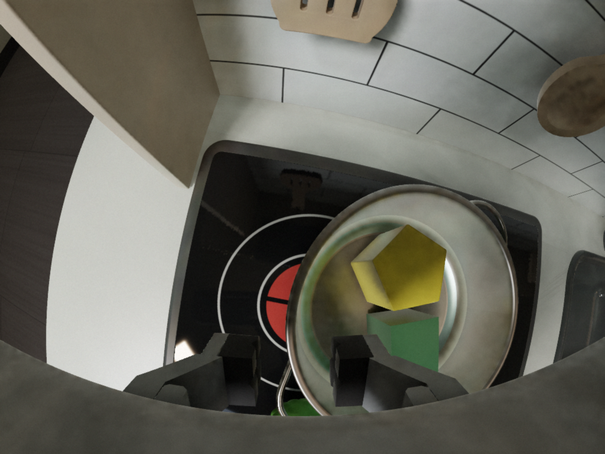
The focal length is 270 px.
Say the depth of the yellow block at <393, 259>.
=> 117 millimeters
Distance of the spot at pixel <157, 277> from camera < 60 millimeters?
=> No
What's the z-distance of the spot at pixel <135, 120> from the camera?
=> 87 millimeters
